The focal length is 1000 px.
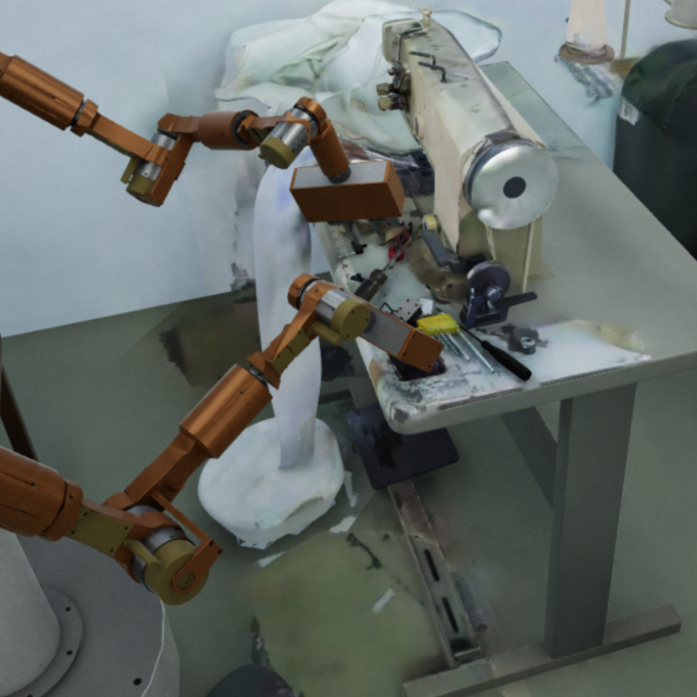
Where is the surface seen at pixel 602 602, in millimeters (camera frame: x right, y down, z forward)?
(468, 468, 1836)

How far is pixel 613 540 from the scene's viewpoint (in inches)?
68.12

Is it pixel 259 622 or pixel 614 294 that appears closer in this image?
pixel 614 294

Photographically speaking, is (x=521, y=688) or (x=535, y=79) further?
(x=535, y=79)

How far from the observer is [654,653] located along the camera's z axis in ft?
6.363

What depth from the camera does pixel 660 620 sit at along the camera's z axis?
6.415 feet

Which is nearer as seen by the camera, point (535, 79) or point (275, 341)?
point (275, 341)

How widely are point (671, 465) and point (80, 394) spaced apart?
1514 mm

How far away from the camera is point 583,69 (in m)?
2.820

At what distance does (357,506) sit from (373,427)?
0.197 meters

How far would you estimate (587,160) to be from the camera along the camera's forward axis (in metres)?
1.862

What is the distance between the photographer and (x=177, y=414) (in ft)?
8.493

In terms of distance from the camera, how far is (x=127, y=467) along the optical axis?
96.66 inches

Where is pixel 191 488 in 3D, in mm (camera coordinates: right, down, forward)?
(-367, 327, 2385)

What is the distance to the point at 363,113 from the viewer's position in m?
2.021

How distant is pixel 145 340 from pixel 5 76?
140.2 centimetres

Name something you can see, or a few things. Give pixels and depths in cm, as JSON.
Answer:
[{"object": "dark bobbin winder", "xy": [485, 296], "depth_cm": 146.0}, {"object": "sewing machine handwheel", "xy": [533, 181], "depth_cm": 140.8}]

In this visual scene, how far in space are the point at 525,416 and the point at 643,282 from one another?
0.498 m
